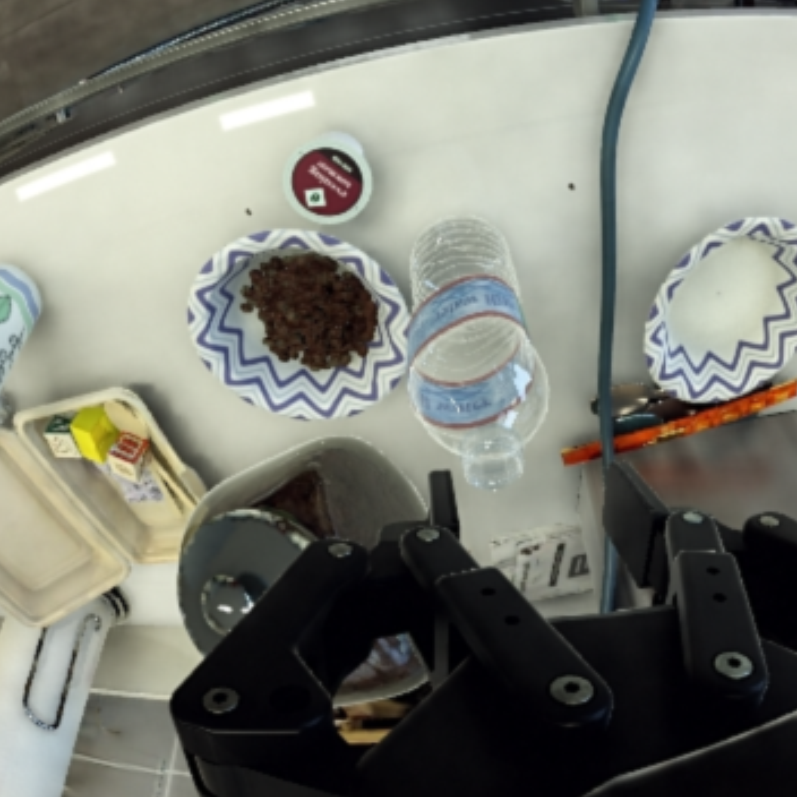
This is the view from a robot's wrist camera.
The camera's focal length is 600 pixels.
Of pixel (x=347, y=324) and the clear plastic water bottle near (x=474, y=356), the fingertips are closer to the clear plastic water bottle near (x=474, y=356).
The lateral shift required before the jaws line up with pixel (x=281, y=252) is 4.7 inches left.
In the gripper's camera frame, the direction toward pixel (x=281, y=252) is up.
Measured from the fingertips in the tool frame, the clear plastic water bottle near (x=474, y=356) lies 0.3 inches left, 0.9 inches up and 3.3 inches forward.
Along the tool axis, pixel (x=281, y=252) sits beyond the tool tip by 9.1 inches.
